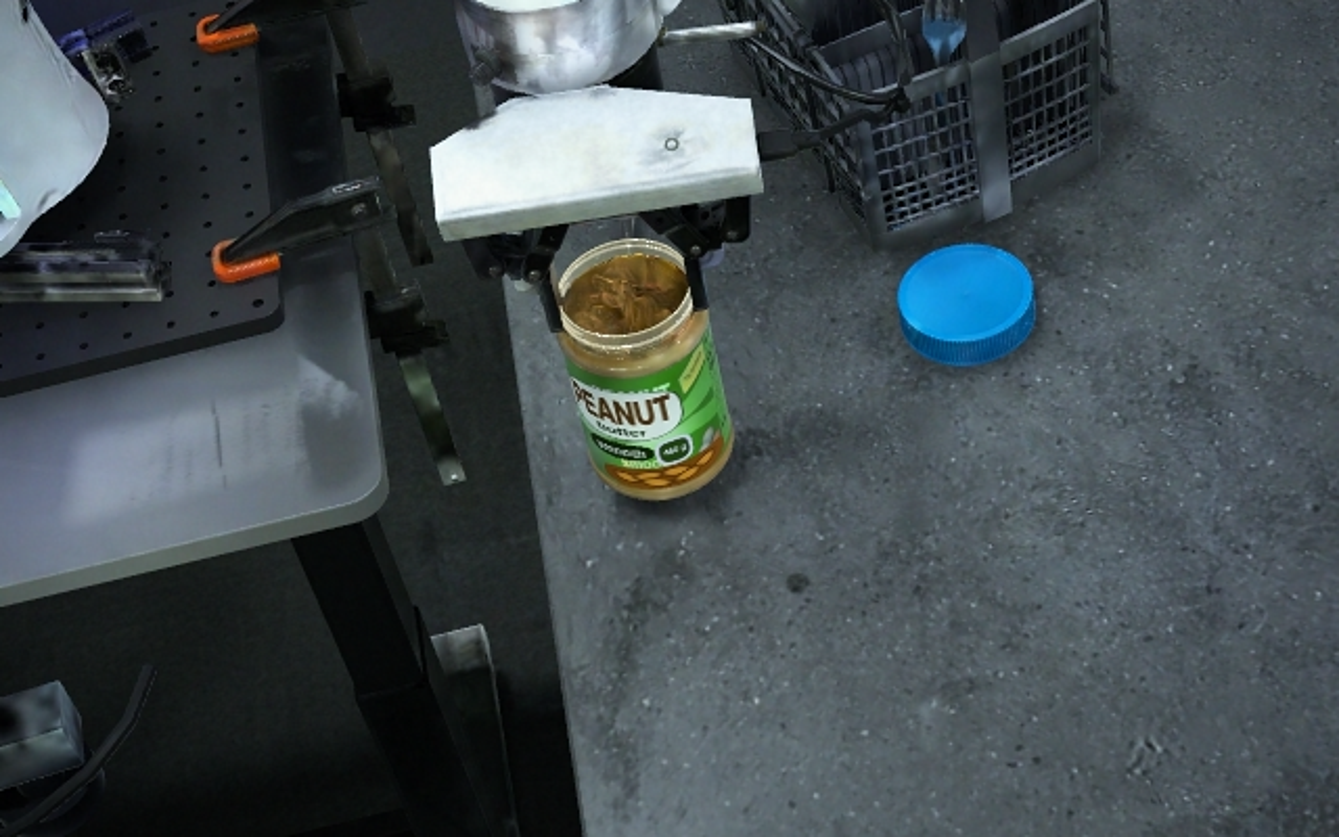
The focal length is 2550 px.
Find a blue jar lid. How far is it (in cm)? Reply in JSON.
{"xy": [973, 325], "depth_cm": 134.0}
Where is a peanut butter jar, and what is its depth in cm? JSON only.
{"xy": [637, 369], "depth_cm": 121.6}
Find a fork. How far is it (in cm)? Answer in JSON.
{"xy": [936, 32], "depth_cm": 130.8}
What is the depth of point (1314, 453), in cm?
126.8
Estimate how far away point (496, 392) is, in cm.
272.8
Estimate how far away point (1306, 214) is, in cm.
137.5
